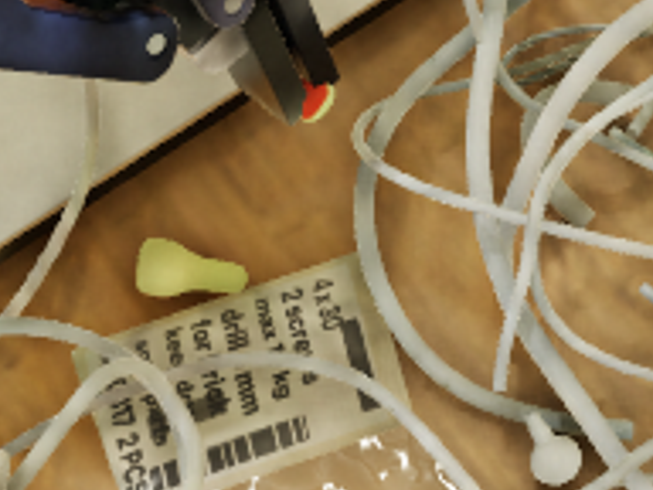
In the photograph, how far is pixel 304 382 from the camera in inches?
11.51

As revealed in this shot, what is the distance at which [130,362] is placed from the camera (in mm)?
232

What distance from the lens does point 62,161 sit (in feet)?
1.016

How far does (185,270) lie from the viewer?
299mm

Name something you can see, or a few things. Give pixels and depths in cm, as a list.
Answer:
- ear plug (168, 270): 29.7 cm

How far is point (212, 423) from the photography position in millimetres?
289

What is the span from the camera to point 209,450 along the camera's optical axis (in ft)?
0.941

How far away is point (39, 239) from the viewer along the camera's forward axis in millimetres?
317

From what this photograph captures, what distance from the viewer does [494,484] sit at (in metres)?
0.284

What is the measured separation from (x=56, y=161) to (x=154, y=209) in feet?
0.094

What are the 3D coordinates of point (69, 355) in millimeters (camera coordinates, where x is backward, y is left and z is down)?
(-303, 66, 29)

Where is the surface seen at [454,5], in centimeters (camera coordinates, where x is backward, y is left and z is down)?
(-33.9, -3.6, -6.7)
